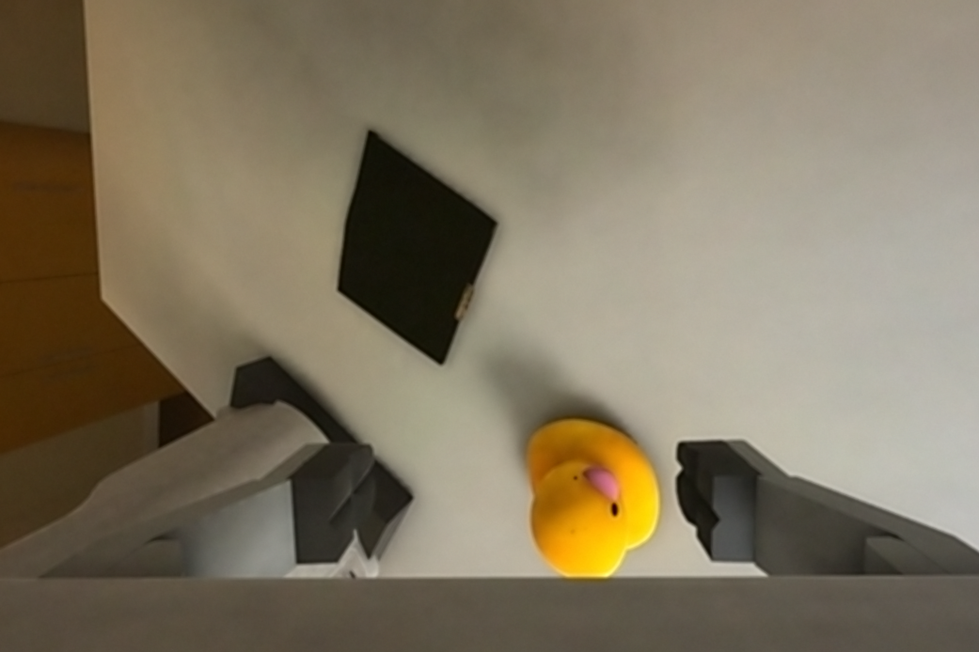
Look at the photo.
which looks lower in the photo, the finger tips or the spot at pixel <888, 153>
the finger tips

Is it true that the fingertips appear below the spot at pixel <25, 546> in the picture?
no

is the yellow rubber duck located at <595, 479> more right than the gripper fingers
yes

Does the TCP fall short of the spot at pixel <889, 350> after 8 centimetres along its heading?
no

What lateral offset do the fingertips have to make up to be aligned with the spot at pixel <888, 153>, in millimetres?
122 millimetres right

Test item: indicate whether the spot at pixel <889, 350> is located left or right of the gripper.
right

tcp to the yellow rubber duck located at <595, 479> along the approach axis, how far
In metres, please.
approx. 0.050 metres

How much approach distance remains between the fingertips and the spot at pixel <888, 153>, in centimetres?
approx. 3.9 centimetres

